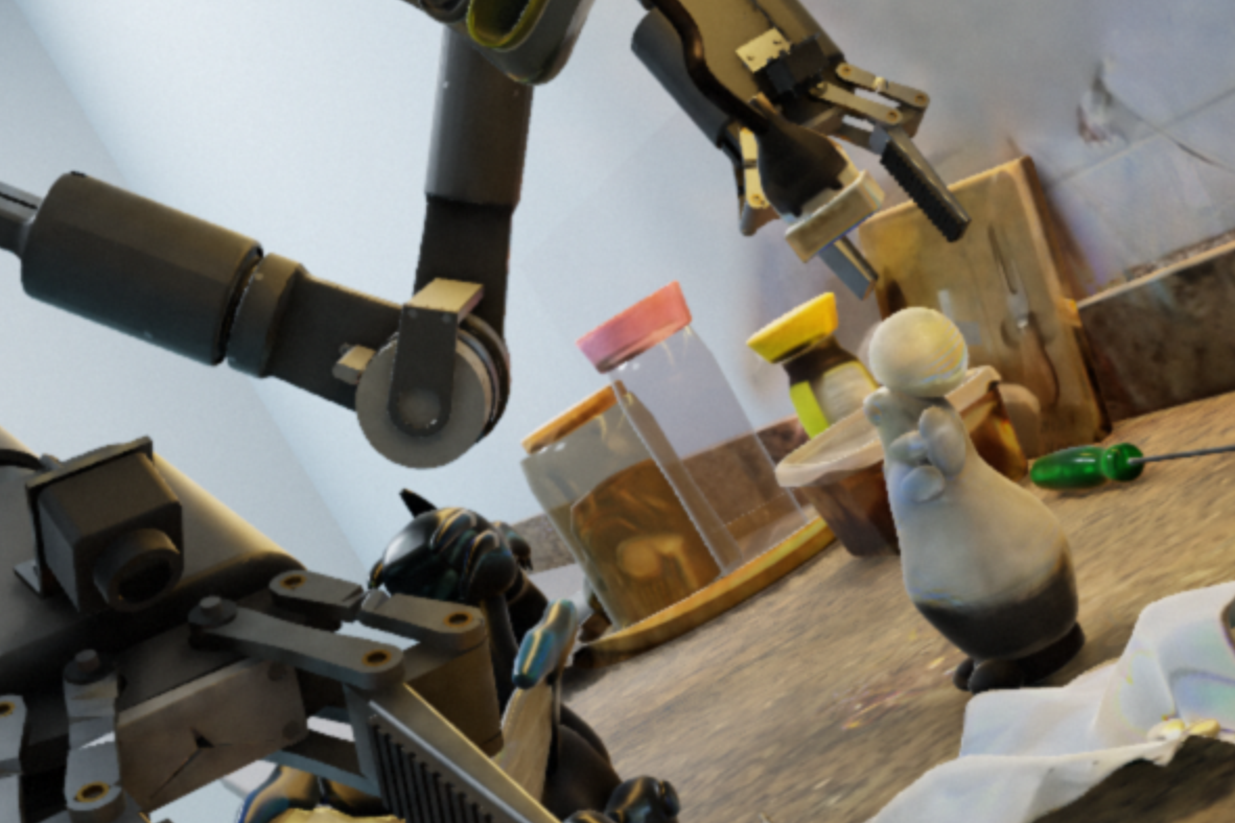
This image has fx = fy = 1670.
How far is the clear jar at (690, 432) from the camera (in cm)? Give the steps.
True size ≈ 7.2 cm
Edge pixels: (652, 457), (739, 402)
Size in the image = sqrt((739 - 652)^2 + (457 - 402)^2) = 103 px
Distance = focal length * true size / size in the image = 1670 * 7.2 / 103 = 116.7 cm
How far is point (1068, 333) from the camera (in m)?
0.977
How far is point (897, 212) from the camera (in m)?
1.106
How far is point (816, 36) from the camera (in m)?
0.888
